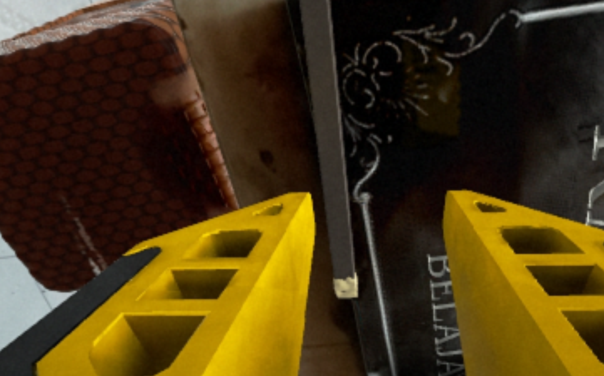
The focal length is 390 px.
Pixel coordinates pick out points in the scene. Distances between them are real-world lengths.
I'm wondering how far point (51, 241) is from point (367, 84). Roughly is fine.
45 centimetres.
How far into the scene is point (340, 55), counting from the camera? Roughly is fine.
11 centimetres.
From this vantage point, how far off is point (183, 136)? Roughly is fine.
37 centimetres.
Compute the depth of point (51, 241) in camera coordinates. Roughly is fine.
46 centimetres.
